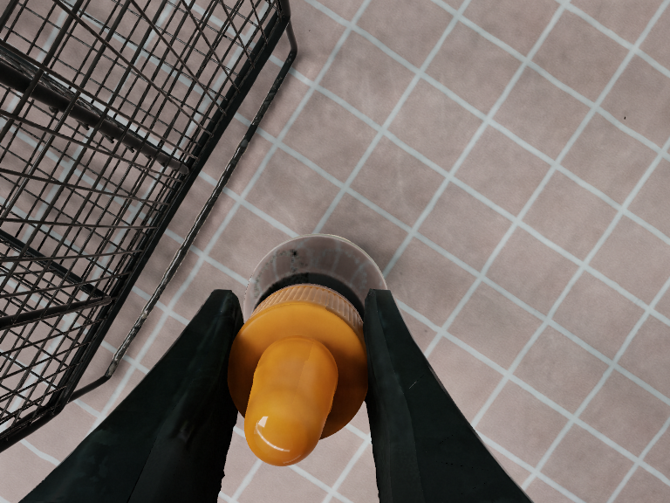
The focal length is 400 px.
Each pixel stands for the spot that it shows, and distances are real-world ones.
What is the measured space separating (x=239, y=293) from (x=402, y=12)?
0.615 ft

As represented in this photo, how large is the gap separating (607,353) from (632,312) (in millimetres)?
28

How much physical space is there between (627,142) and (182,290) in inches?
10.75

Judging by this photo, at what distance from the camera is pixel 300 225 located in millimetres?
236

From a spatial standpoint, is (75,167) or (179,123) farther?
(179,123)

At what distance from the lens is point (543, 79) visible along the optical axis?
0.230 meters

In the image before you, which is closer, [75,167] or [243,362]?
[243,362]

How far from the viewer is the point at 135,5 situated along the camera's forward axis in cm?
10.1

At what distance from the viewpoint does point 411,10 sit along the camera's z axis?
0.749 ft

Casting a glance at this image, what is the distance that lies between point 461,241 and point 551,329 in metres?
0.074

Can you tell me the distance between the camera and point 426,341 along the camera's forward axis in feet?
0.782

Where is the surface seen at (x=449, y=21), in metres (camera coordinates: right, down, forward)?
(0.066, -0.132, 0.229)

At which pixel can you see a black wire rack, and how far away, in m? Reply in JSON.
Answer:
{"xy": [20, 74], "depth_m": 0.085}

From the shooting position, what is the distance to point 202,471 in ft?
0.222

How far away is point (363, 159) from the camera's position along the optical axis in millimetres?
234

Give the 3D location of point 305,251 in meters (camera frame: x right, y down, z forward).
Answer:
(-0.010, 0.000, 0.132)

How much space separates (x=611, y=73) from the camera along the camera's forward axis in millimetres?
229

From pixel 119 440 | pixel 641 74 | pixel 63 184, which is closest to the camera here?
pixel 119 440
